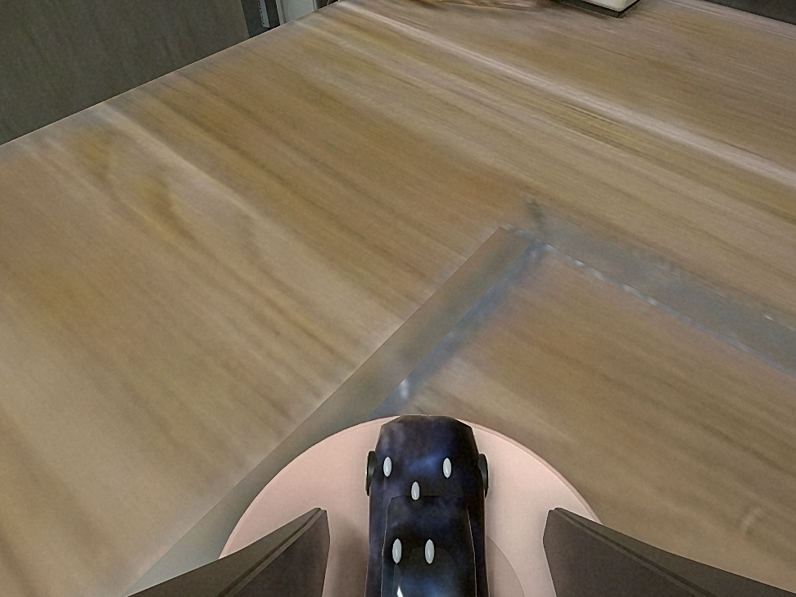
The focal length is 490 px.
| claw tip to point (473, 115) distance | 20.0 cm |
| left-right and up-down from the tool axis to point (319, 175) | 4.5 cm left and 4.0 cm up |
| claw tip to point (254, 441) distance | 6.0 cm |
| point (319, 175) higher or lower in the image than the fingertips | higher |
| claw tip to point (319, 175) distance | 15.7 cm |
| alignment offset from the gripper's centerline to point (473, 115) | 2.6 cm right and 5.8 cm up |
